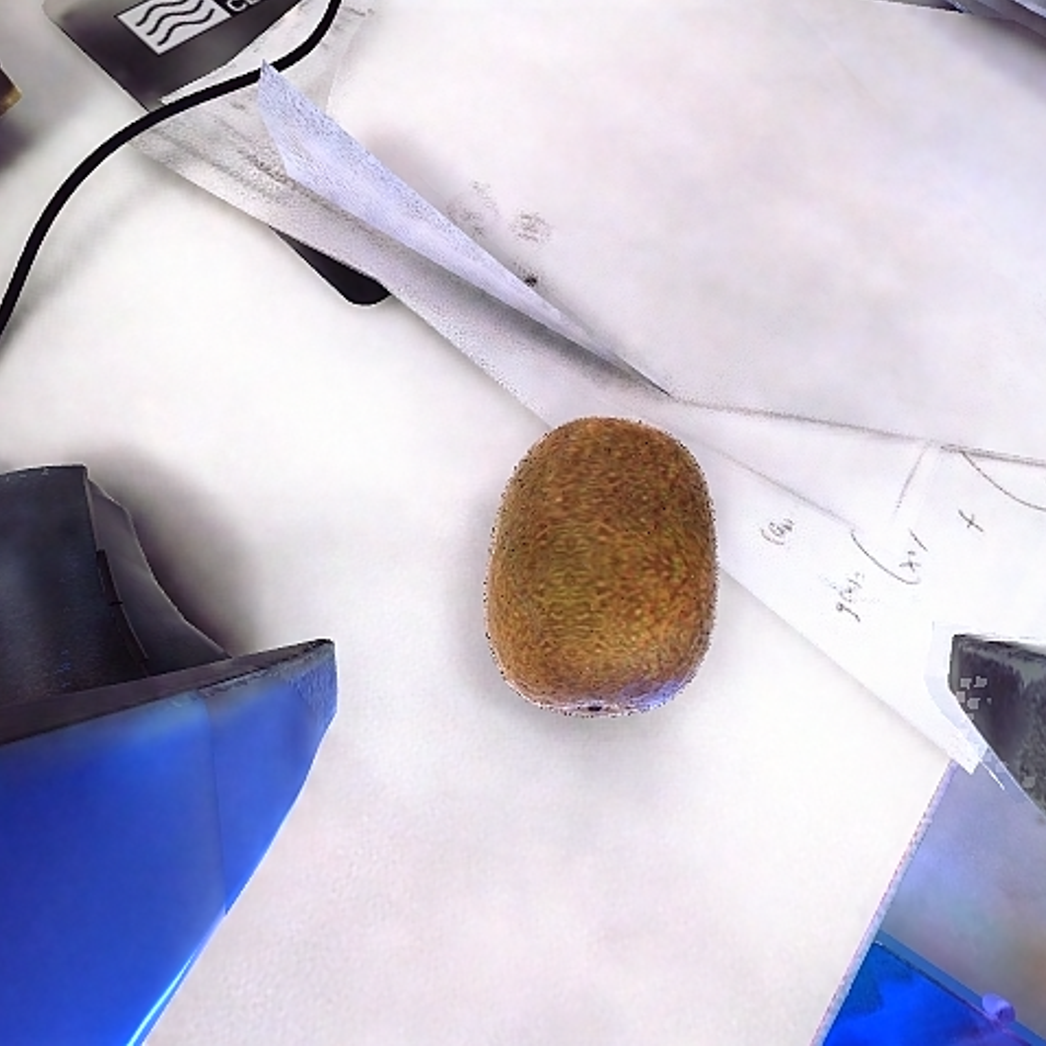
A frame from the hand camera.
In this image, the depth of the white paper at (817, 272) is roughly 20.6 centimeters.
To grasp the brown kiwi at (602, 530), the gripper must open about 5.1 centimeters.
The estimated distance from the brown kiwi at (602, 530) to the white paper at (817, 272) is 14.6 centimeters.
